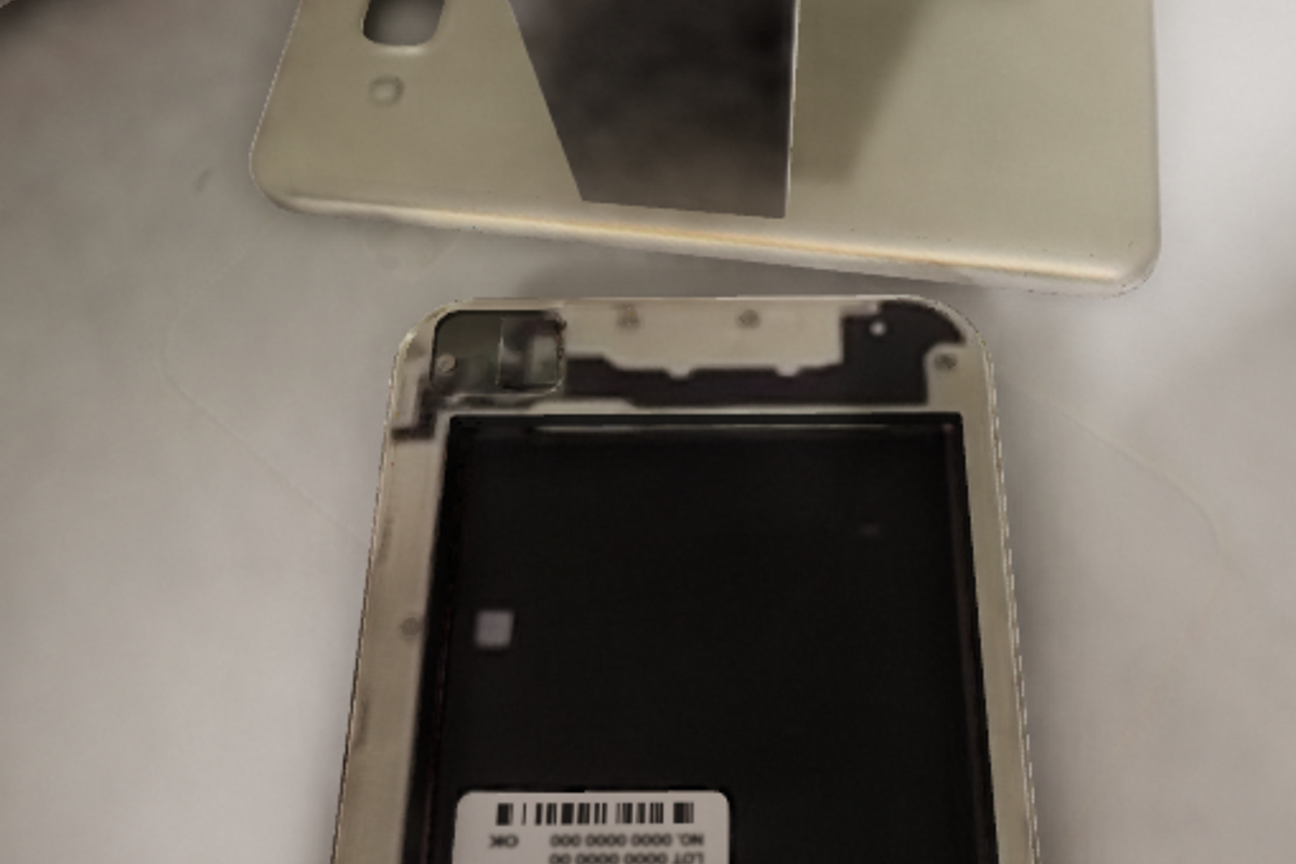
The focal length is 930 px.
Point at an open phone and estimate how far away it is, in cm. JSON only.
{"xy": [600, 608], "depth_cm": 11.4}
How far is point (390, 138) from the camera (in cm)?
15.5
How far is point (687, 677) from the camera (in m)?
0.11
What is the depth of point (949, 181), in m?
0.15
